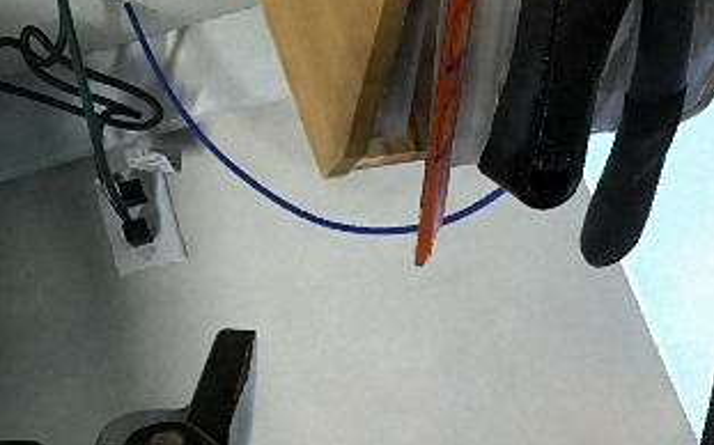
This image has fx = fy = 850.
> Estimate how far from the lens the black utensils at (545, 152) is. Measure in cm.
26.0 cm
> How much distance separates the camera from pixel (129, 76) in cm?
89.3 cm
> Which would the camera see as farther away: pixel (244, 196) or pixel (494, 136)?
pixel (244, 196)
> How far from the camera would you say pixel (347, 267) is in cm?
86.1 cm
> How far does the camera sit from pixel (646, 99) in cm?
28.6 cm
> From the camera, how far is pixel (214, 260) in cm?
86.1 cm
